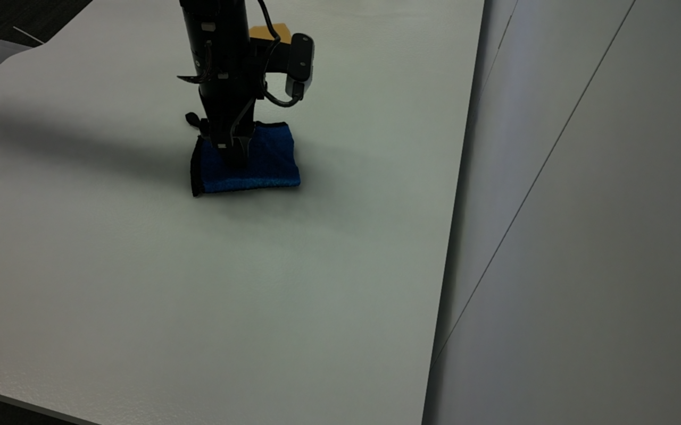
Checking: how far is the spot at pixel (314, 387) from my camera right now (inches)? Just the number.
19.8
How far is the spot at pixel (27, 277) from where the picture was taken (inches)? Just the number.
21.2
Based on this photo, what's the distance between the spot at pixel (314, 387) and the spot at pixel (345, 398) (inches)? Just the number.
1.1
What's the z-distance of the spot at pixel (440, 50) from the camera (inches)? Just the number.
34.6
